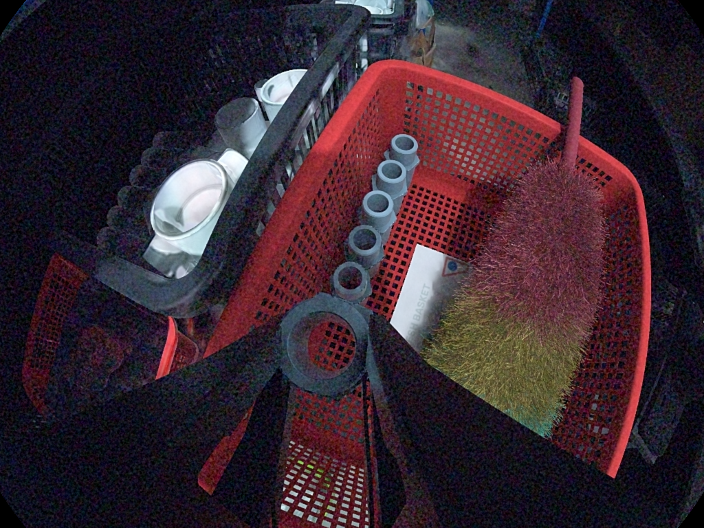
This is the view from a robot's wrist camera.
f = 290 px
**Question:** distance pixel <623, 381> and the pipe fitting @ <293, 334>
Measure in inches. Roughly is fine. Spell it out.
**Answer:** nine inches

**Question:** Need the farther of the black crate @ <229, 243> and the red plastic basket @ <190, 354> from the camera.
**Answer:** the red plastic basket

**Question:** Length of the straight line joining the red mesh basket @ <421, 303> and pixel <113, 359> (inches)? Roughly is fine. Spell it out.
**Answer:** thirteen inches

**Question:** Find the depth of the red mesh basket @ <421, 303>. Measure in inches. Roughly is fine. Spell it out.
**Answer:** ten inches

**Question:** Can you tell how much farther the camera is from the multicolor feather duster @ <541, 223> than from the pipe fitting @ <293, 334> (inches)? Roughly is fine. Spell it out.
**Answer:** three inches

**Question:** Please tell me the depth of pixel <113, 359> as seen from the camera. Measure in inches. Roughly is fine. Spell it out.
**Answer:** nine inches

**Question:** Range to pixel <217, 308> (inches)? Roughly is fine. Spell it out.
**Answer:** fifteen inches

